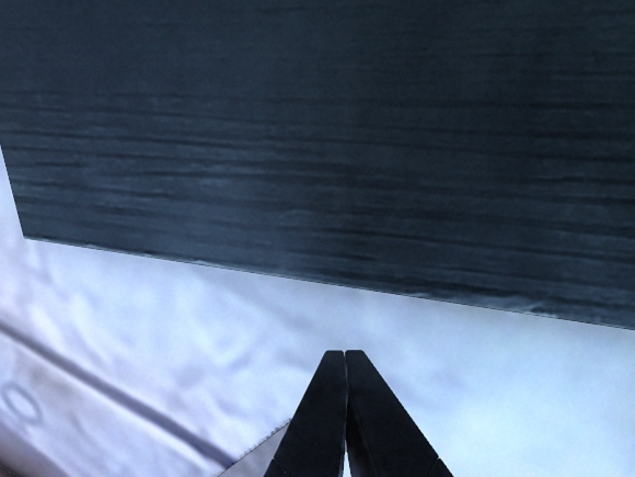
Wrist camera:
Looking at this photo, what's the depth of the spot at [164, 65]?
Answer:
11.8 cm
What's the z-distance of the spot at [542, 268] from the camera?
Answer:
10.6 cm
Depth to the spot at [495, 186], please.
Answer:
10.3 cm
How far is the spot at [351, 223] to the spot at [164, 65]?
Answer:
5.9 cm
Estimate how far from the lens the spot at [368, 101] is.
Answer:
10.6 cm
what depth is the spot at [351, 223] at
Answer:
11.7 cm
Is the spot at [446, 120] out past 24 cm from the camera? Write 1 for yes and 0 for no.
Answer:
0
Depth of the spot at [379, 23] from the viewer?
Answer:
9.9 cm
